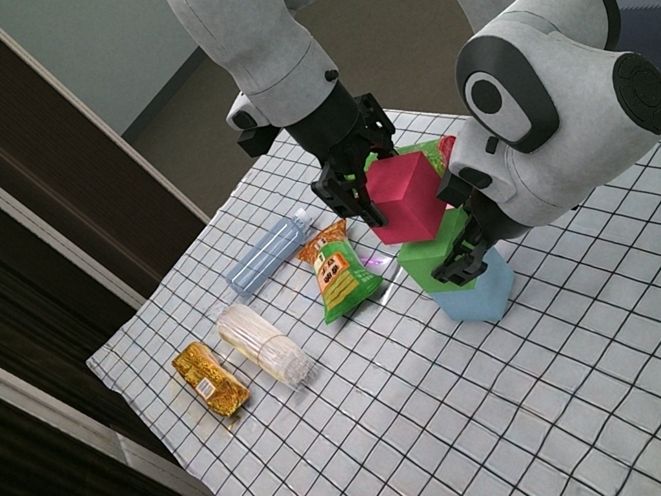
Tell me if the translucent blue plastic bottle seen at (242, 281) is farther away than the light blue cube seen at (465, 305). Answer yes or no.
Yes

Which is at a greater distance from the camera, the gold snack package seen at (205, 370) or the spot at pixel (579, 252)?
The gold snack package seen at (205, 370)

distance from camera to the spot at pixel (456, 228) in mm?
About 866 mm

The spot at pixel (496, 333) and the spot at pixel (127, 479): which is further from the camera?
The spot at pixel (127, 479)

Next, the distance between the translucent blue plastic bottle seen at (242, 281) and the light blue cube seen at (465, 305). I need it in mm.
About 458 mm

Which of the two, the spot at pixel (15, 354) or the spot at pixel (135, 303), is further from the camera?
The spot at pixel (135, 303)

